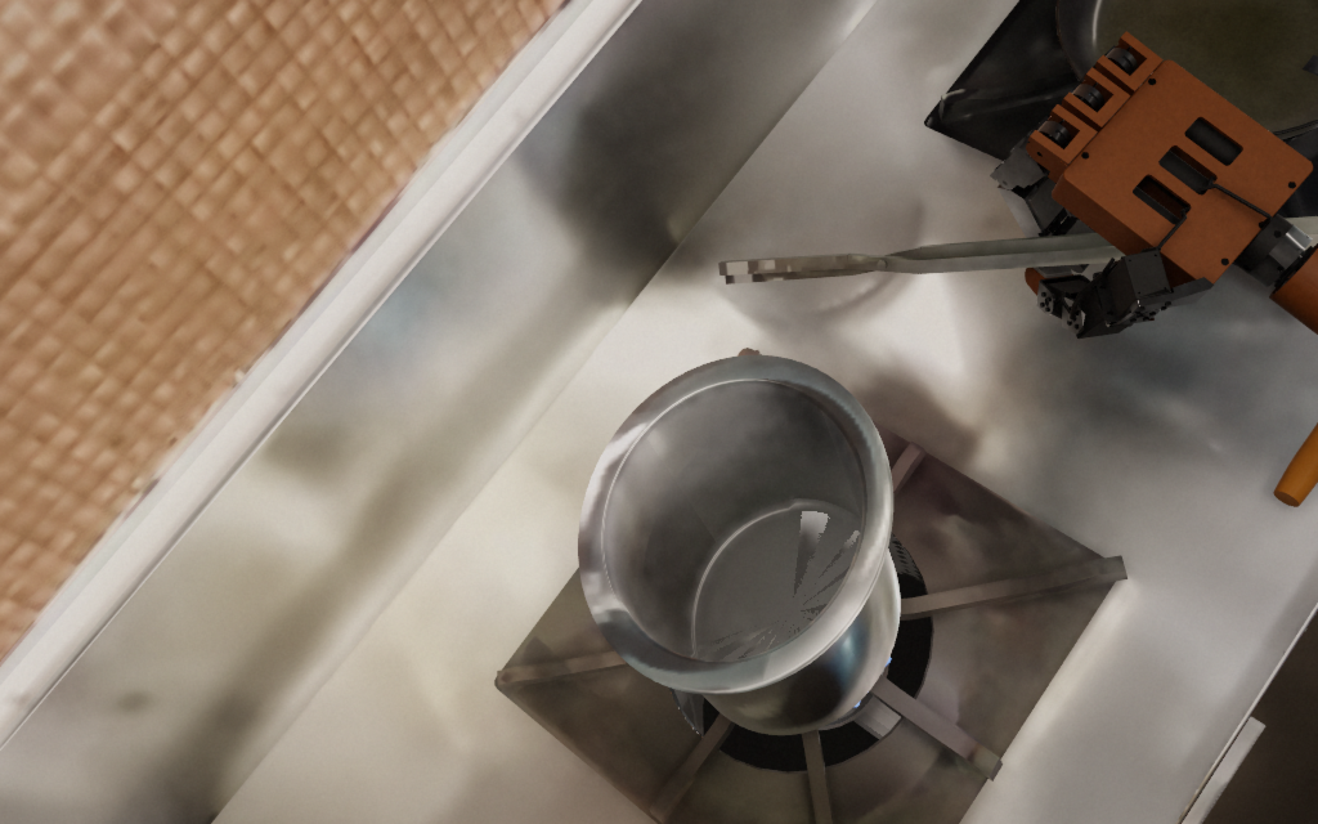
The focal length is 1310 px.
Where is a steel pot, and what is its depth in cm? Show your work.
Pixel: (774, 527)
Edge pixels: (724, 358), (749, 729)
Size in pixels = √((749 − 724)² + (729 − 358)²) = 372 px
True size ≈ 27.4 cm
Distance from the camera = focal length × true size ÷ size in pixels = 1310 × 27.4 ÷ 372 = 96.5 cm
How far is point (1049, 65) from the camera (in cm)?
120.0
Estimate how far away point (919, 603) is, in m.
1.004
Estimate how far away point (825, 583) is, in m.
1.021
